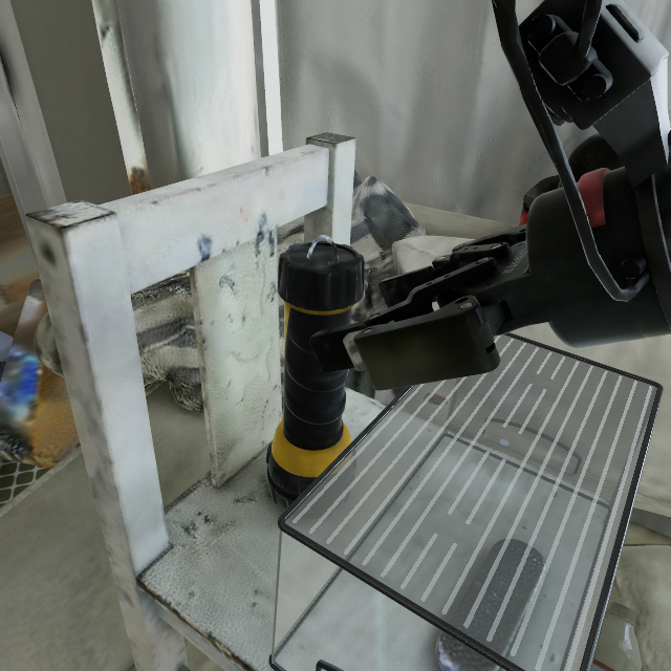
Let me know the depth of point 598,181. approx. 0.221 metres
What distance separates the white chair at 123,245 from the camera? approx. 0.282 metres
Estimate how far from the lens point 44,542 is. approx. 0.507 metres
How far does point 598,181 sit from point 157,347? approx. 0.506 metres
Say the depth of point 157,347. approx. 0.618 metres
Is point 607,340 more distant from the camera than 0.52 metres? no
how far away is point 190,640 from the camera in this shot approx. 0.390 metres
